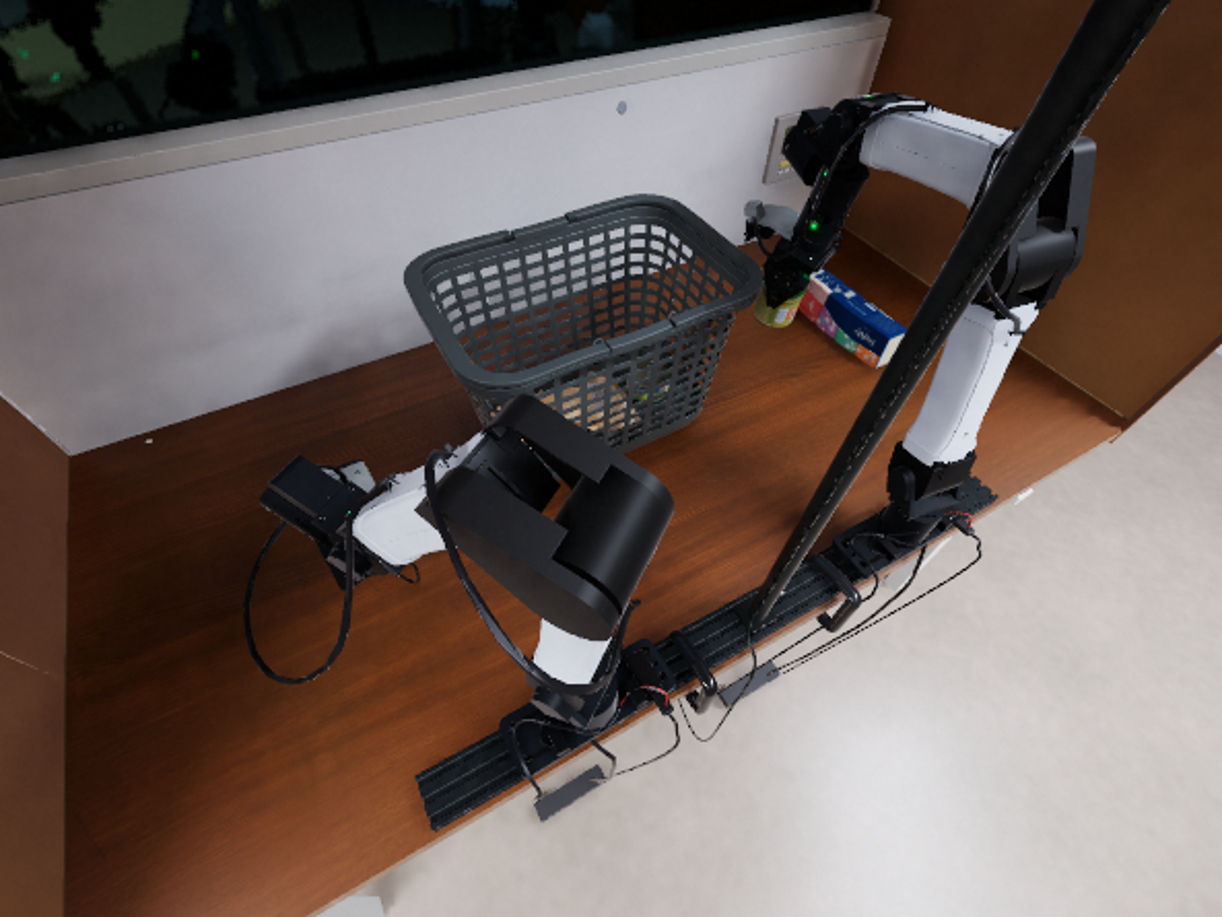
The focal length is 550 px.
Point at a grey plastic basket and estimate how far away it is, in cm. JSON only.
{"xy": [477, 386], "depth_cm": 61.3}
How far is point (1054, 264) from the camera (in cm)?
50.1
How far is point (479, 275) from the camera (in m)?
0.792
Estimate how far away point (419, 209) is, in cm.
88.3
